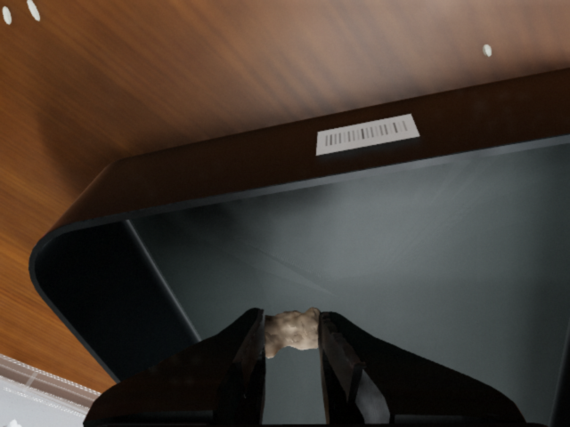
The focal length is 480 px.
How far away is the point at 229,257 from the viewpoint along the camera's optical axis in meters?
0.189

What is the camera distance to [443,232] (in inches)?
6.90

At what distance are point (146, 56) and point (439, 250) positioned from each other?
0.123 m

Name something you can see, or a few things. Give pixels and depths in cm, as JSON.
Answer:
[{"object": "clear plastic container", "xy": [41, 378], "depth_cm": 24.0}, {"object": "food crumb", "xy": [287, 326], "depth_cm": 14.7}]

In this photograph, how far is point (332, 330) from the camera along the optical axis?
0.122 m

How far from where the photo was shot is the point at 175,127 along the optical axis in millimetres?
155

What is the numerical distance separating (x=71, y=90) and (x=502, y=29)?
0.416 feet

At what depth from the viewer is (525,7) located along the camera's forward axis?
0.127 m

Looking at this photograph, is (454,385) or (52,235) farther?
(52,235)

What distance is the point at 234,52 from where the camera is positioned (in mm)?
138

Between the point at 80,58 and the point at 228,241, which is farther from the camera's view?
the point at 228,241

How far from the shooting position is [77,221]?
12.4cm

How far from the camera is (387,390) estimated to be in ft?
0.247

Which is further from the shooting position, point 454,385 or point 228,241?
point 228,241

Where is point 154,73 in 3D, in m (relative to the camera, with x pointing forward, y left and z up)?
(0.143, 0.039, 0.042)

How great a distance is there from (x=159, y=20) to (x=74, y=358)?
18.5 cm

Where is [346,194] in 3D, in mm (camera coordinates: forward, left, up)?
(166, -21, 7)

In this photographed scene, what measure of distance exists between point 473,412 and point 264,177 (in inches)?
2.73
